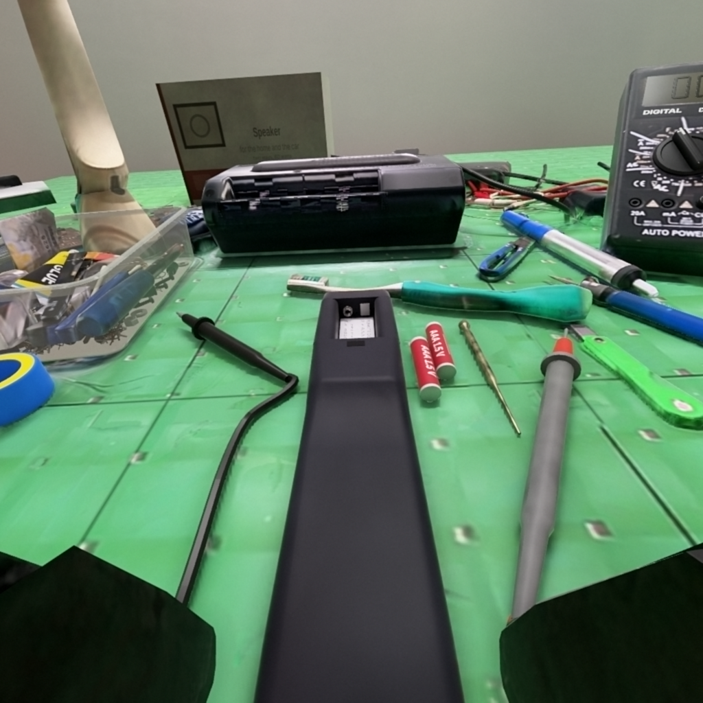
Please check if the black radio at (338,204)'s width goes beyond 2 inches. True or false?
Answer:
True
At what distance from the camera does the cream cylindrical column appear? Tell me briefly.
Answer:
Looks like 11.2 inches.
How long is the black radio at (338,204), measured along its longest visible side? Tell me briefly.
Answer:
That's around 9.0 inches.
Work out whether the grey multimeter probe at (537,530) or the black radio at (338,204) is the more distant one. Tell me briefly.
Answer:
That's the black radio.
